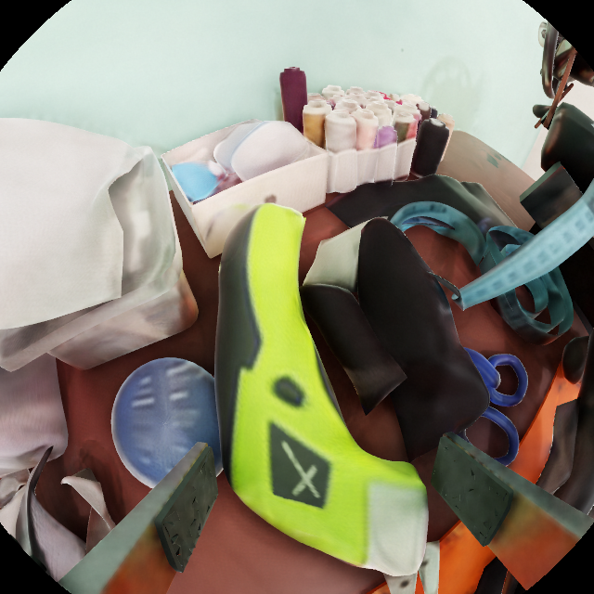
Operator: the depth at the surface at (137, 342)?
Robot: Roughly 0.124 m from the viewpoint.
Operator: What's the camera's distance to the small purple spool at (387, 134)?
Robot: Roughly 0.165 m from the viewpoint.
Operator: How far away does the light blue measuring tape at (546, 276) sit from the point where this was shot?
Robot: That's 0.138 m.
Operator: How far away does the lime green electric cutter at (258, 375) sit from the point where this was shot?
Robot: Somewhere near 0.092 m.
